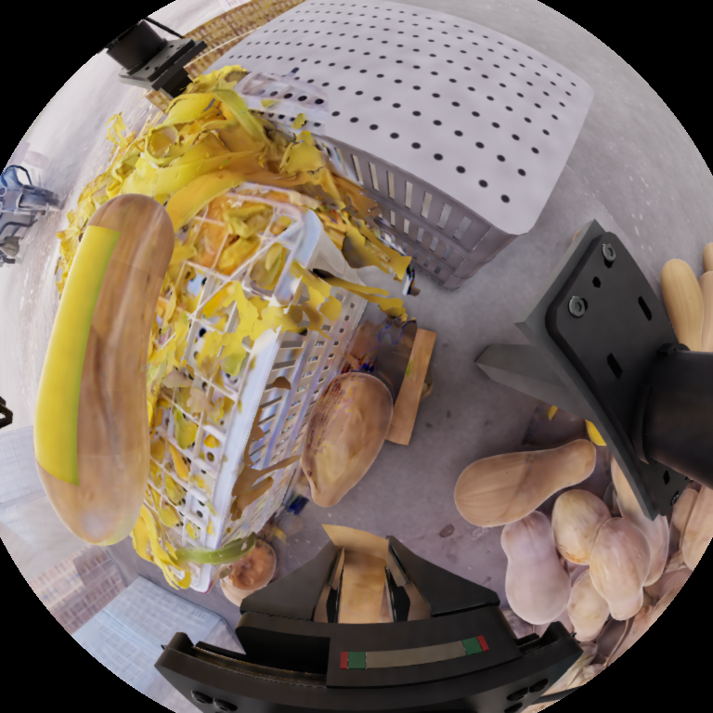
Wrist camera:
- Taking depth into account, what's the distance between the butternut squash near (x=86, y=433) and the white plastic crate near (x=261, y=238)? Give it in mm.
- Close to 209mm.
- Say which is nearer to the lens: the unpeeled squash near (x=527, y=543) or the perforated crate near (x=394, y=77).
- The perforated crate, I think.
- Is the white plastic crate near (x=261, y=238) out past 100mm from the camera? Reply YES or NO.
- YES
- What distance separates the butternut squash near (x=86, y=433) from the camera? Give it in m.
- The camera is 0.131m from the butternut squash near (x=86, y=433).
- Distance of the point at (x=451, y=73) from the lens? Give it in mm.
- About 165mm from the camera.
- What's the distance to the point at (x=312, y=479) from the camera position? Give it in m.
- Somewhere near 0.409m.
